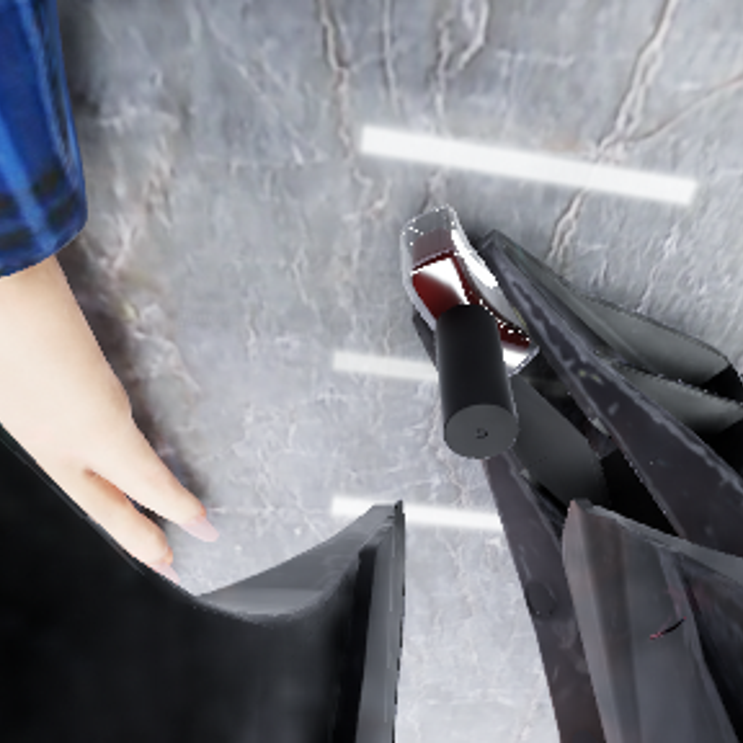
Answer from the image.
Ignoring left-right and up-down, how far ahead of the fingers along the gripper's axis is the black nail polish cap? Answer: 1.5 centimeters.
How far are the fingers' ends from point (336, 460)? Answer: 11.3 centimeters.
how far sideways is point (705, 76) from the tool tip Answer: Right 5.1 centimeters.
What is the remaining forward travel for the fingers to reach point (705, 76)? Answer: 7.9 centimeters.
